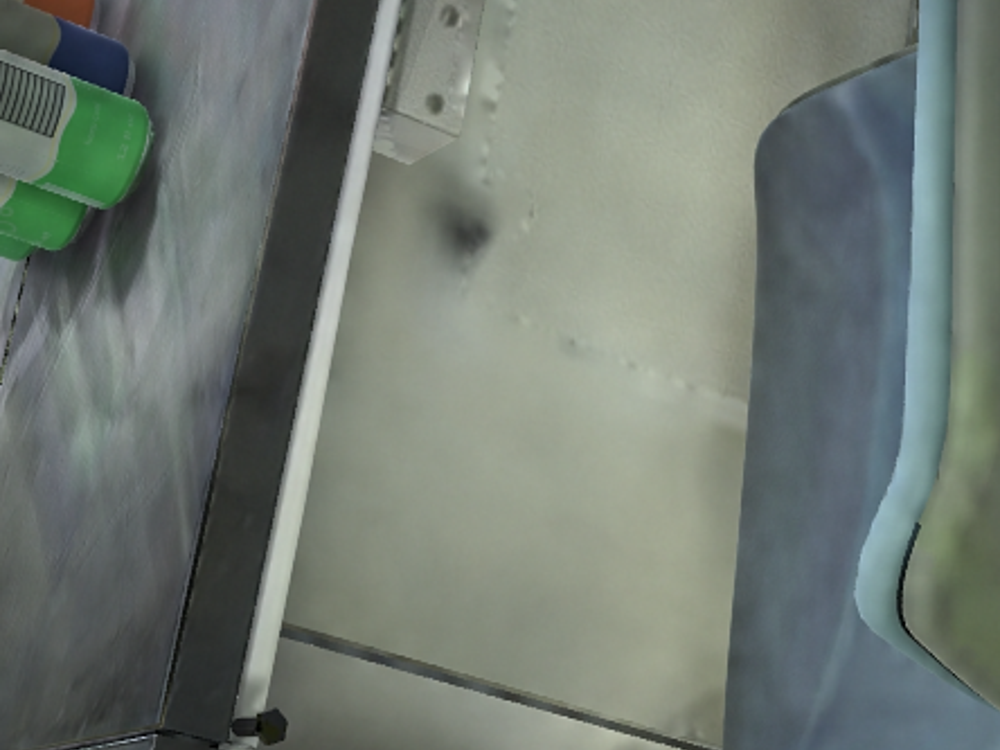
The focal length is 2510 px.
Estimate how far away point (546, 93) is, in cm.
182.8
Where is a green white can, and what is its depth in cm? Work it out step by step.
Location: (95, 161)
Opposite edges: (43, 189), (84, 81)
Size in the image = √((84 − 43)² + (189 − 81)²) = 116 px
Actual size ≈ 6.6 cm
Distance = focal length × actual size / size in the image = 2510 × 6.6 / 116 = 142.8 cm
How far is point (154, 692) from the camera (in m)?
1.203
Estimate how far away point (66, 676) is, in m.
1.304
